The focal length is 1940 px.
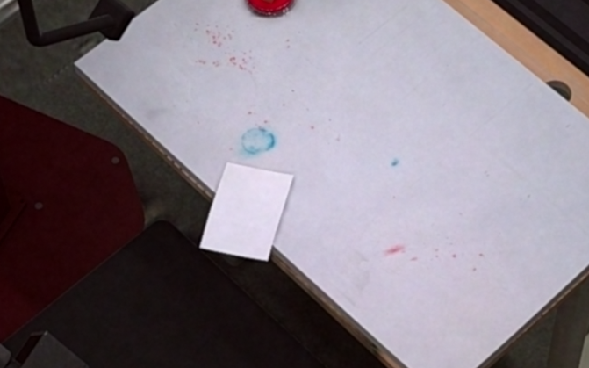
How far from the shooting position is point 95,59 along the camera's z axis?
3004 mm

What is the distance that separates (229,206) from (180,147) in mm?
131

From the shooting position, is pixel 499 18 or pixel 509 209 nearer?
pixel 509 209

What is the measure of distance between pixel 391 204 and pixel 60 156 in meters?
0.771

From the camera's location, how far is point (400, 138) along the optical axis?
291.6 cm

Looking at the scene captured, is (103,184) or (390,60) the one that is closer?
(390,60)

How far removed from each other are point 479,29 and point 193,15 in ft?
1.478

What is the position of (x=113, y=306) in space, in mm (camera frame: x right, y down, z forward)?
(-278, 188, 2983)

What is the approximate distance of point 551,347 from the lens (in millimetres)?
3309

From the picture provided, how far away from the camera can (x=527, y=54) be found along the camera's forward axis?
301.6 cm

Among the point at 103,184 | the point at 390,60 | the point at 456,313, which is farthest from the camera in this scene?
the point at 103,184

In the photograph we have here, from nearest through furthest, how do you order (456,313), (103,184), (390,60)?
(456,313) < (390,60) < (103,184)

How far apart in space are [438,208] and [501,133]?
0.166 metres

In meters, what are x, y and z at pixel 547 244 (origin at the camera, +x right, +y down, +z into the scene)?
(0.368, 0.088, 2.810)

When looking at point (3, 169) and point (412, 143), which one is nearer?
point (412, 143)

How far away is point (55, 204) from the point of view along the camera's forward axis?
3338 millimetres

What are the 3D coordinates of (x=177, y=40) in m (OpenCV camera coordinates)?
(-0.182, -0.223, 3.021)

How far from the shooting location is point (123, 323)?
2.967 metres

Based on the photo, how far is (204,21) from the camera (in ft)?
9.973

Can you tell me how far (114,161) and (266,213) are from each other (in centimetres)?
60.3

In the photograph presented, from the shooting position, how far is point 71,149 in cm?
339.6

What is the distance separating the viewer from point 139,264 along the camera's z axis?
302.1cm

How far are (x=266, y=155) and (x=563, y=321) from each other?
2.086ft
